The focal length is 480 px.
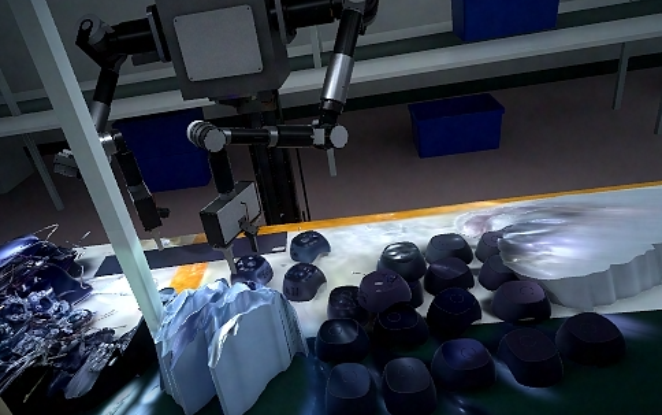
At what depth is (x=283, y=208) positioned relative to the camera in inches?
74.09

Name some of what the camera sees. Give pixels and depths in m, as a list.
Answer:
- tall square post [48, 65]: 0.653 m
- dark rounded housing [307, 274]: 1.046 m
- plastic wrap [562, 244]: 0.973 m

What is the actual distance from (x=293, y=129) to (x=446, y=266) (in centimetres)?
45.3

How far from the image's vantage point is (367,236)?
1.228 metres

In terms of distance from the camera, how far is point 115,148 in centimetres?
108.4

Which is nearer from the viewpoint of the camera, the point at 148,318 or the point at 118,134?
the point at 148,318

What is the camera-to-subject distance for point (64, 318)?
3.429ft

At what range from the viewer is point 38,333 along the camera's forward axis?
944 mm

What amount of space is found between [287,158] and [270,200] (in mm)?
214

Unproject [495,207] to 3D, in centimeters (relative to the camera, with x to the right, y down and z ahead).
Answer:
(42.1, 0.1, 126.1)

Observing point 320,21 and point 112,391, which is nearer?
point 112,391

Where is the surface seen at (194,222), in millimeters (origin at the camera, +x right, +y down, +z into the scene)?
(-881, 97, 3030)

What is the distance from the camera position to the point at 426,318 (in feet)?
3.079

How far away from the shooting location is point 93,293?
115.1 centimetres

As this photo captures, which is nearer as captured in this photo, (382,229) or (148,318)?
(148,318)

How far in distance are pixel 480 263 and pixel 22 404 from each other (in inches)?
37.55

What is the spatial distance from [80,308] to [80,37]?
0.775m

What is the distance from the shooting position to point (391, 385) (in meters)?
0.756
